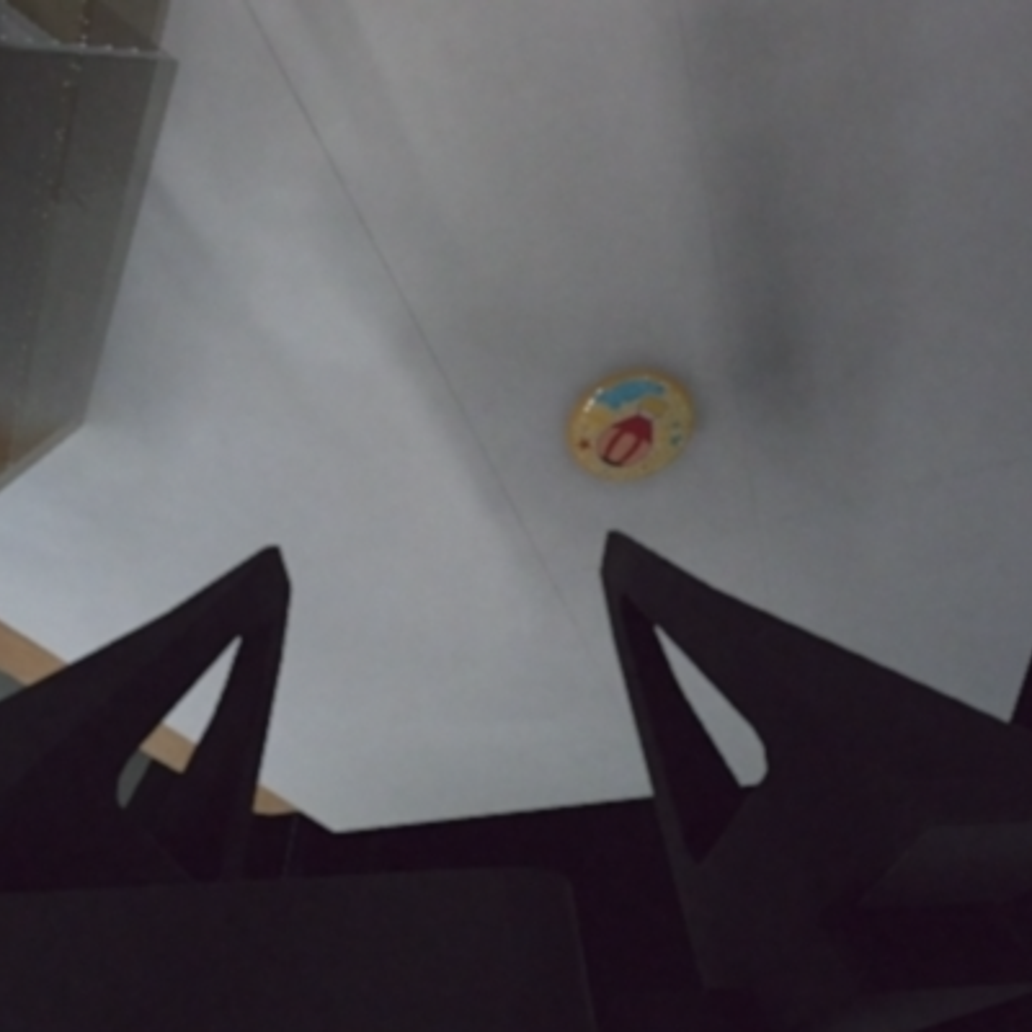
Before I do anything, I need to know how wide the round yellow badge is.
Around 4.3 centimeters across.
